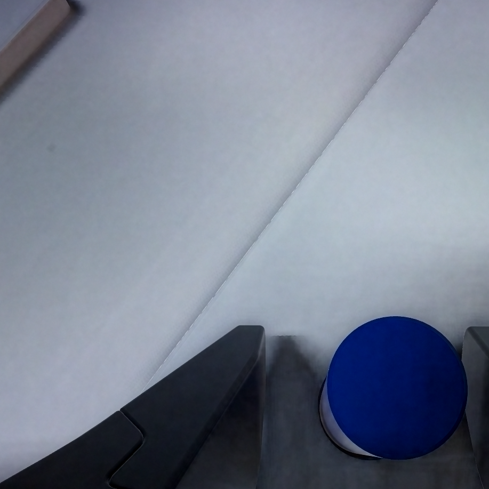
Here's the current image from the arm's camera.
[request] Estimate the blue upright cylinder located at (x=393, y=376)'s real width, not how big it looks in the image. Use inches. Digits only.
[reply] 0.6
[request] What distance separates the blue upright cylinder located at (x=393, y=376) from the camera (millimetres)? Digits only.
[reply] 81
